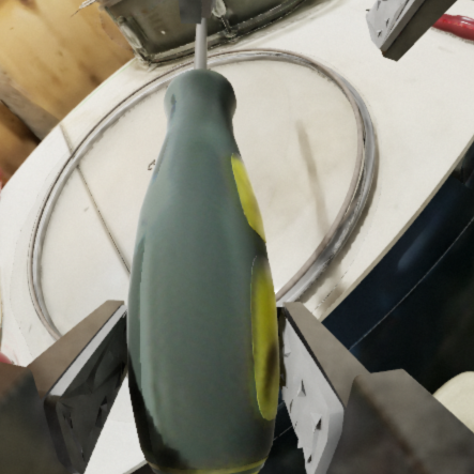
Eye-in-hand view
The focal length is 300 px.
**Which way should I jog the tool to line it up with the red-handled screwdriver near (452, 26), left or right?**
right

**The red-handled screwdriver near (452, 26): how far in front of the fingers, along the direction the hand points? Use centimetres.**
18 cm

